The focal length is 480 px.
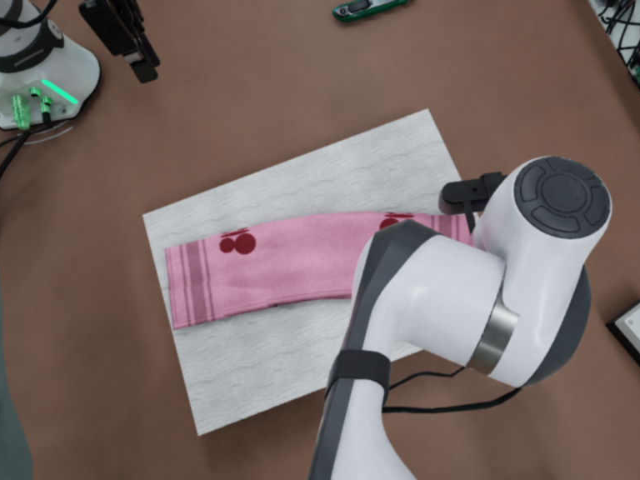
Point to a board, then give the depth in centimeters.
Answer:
[261,376], 70.9 centimeters

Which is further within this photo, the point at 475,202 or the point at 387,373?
the point at 475,202

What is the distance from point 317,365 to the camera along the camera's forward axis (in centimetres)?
70.0

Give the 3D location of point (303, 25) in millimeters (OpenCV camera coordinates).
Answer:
(-31, -426, 950)

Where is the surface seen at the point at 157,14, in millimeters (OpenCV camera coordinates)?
(-331, -464, 1009)

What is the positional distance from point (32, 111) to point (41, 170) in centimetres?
11.6

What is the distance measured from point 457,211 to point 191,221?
44.4 centimetres

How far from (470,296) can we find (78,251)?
764mm

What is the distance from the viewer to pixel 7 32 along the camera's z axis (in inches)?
31.18

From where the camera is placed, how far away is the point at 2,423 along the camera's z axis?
1.594m

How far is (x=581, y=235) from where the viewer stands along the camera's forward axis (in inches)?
12.48

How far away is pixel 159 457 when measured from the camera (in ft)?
2.536

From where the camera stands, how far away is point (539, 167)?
340 mm

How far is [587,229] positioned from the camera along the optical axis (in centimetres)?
31.7

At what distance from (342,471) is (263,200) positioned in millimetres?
562

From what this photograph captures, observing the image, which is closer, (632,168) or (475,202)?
(475,202)

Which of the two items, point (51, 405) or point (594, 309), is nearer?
point (594, 309)

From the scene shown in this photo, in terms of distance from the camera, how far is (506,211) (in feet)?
1.132
